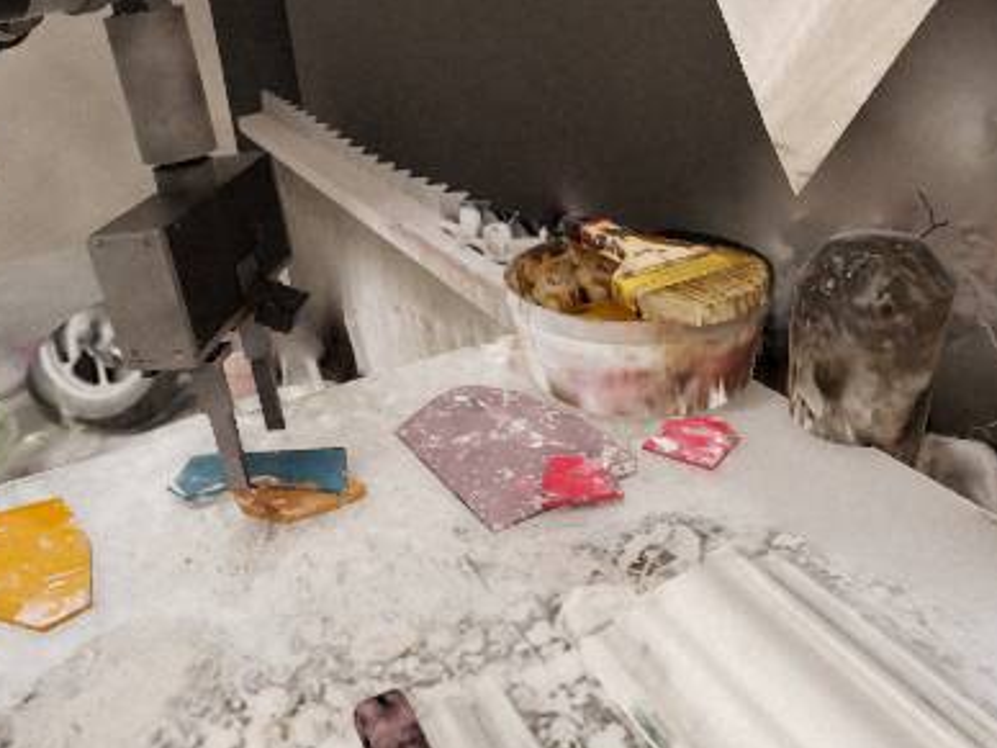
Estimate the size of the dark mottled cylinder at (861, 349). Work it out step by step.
Physical span: about 13.8 cm
Endpoints: (842, 444), (887, 229)
Apparent span = sqrt((887 - 842)^2 + (444 - 229)^2) = 220 px
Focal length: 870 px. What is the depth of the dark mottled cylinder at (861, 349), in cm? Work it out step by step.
Depth = focal length * physical span / apparent span = 870 * 13.8 / 220 = 54.6 cm
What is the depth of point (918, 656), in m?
0.385
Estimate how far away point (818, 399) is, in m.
0.556
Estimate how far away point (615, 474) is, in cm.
54.6
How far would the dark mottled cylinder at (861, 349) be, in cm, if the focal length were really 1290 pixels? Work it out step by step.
Depth = focal length * physical span / apparent span = 1290 * 13.8 / 220 = 80.9 cm
